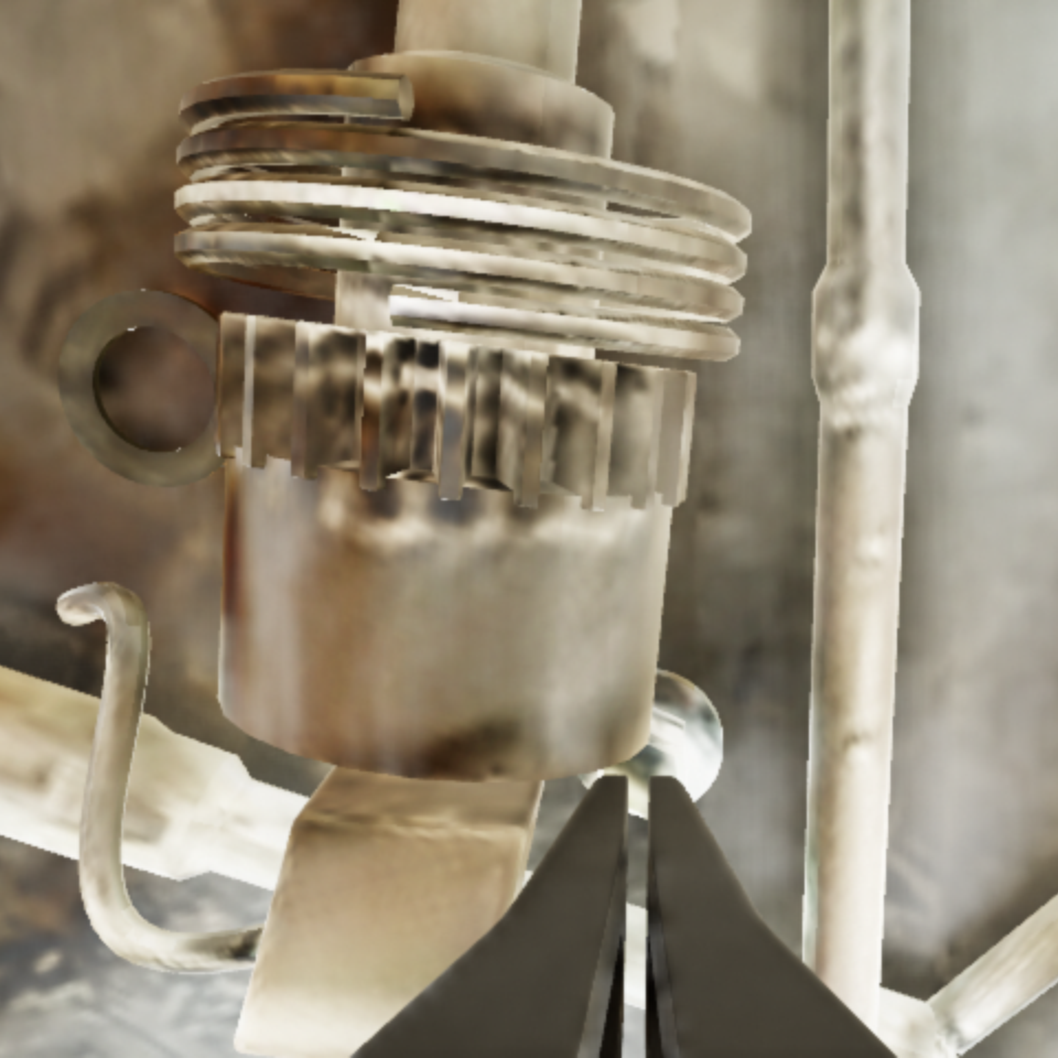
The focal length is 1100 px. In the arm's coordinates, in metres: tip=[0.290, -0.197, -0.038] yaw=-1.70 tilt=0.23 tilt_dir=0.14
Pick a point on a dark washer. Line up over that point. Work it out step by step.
Dark washer: at (113, 320)
Where the gripper would land: (640, 799)
Offset right in the picture ≈ -0.059 m
Offset up in the picture ≈ 0.051 m
Picture right, in the arm's axes = (cos(yaw), sin(yaw)) = (cos(-1.70), sin(-1.70)) = (-0.129, -0.992)
Picture up, in the arm's axes = (-sin(yaw), cos(yaw)) = (0.992, -0.129)
Move = offset right · picture right + offset up · picture up = -0.059 · (-0.129, -0.992) + 0.051 · (0.992, -0.129) = (0.058, 0.052) m
Goal = tip + move = (0.290, -0.197) + (0.058, 0.052) = (0.348, -0.145) m
Length of the move = √(0.058² + 0.052²) = 0.078 m
Lined up before moving (within 0.02 m)? 0.078 ≥ 0.02, so no
